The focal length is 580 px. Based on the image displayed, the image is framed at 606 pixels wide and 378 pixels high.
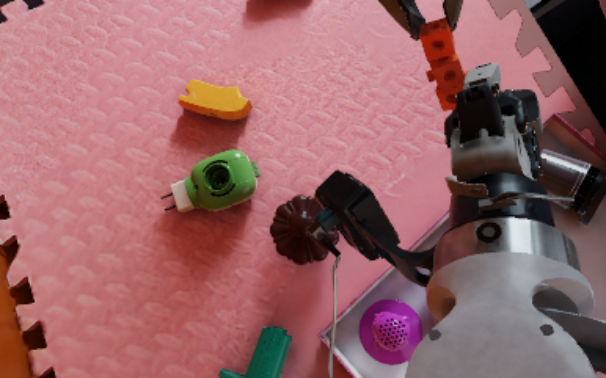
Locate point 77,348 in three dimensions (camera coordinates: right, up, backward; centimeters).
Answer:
(-22.1, -15.7, -56.5)

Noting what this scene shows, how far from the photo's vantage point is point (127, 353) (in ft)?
1.837

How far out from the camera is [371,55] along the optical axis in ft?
1.972

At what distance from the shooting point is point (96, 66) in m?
0.630

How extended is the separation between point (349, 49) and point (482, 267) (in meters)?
0.376

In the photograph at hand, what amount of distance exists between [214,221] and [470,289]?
0.350 meters

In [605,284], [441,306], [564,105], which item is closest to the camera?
[441,306]

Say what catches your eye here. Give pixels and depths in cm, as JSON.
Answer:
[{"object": "clear cup black filter", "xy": [589, 198], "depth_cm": 50.2}]

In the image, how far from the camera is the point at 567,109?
1.861ft

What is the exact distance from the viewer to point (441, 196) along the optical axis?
56.2 centimetres

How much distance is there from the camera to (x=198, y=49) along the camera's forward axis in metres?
0.623

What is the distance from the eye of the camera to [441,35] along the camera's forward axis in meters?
0.392

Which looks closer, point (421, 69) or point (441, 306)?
point (441, 306)

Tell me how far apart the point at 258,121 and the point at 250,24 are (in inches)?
4.45

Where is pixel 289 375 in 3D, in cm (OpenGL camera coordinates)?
(-1.3, -17.3, -54.2)

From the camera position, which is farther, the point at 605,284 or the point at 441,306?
the point at 605,284

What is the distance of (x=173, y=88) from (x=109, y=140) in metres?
0.088

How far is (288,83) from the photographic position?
0.605 meters
